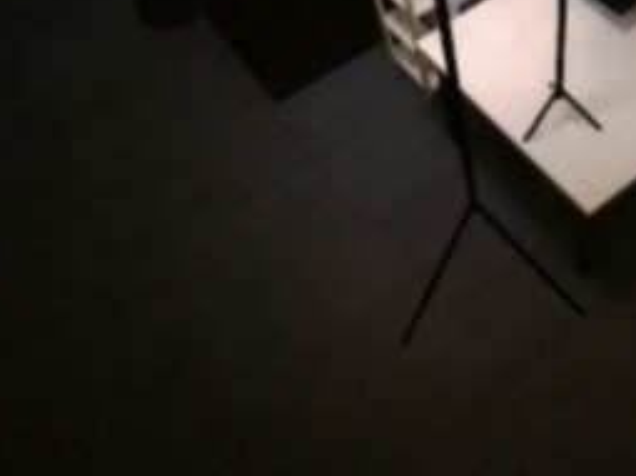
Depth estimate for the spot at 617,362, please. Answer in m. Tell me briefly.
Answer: Maybe 1.6 meters.
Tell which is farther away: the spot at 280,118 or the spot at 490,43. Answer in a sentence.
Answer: The spot at 280,118 is the farther one.
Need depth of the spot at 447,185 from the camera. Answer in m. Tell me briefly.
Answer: Close to 2.0 meters.
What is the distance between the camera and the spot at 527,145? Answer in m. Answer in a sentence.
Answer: It's 1.5 meters away.
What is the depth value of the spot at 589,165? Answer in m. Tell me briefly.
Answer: Looks like 1.4 meters.
